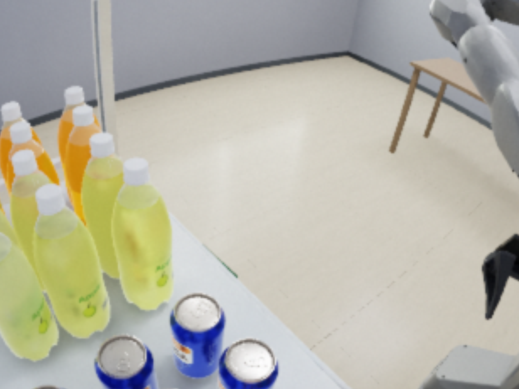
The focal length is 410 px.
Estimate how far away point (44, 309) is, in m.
0.476
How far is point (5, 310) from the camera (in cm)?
41.4
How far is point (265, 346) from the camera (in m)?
0.436
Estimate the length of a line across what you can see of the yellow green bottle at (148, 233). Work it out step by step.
Physical size ≈ 7.7 cm
Edges: (111, 235), (171, 232)
Size in pixels = √((171 - 111)² + (235 - 232)²) = 60 px
